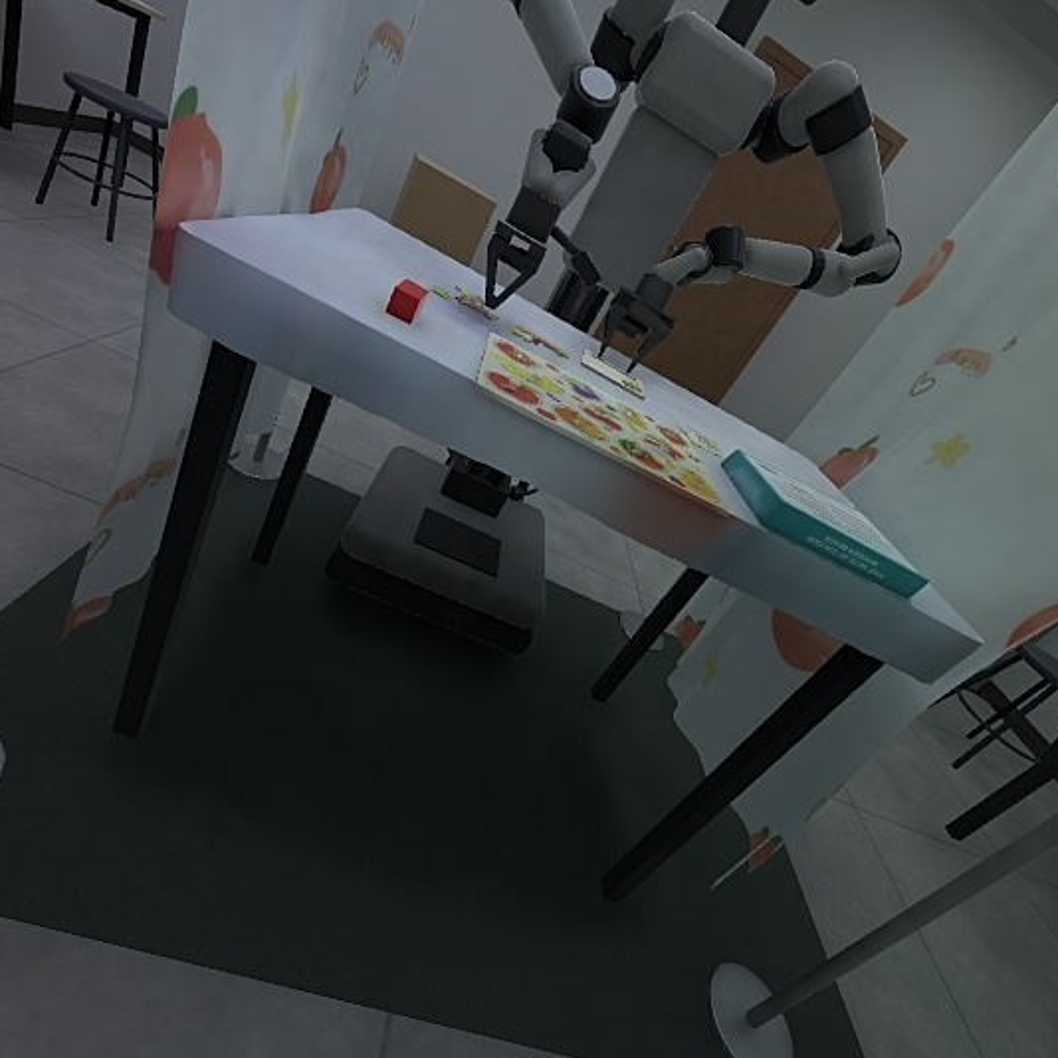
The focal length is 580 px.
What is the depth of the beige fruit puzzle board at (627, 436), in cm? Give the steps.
True span: about 28.4 cm
Edge pixels: (481, 359), (715, 483)
Span in the image = sqrt((715 - 481)^2 + (483 - 359)^2) = 265 px
Distance = focal length * true span / span in the image = 580 * 28.4 / 265 = 62.2 cm
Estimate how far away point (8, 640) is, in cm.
87.4
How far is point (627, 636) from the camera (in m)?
1.71
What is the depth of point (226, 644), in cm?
104.8
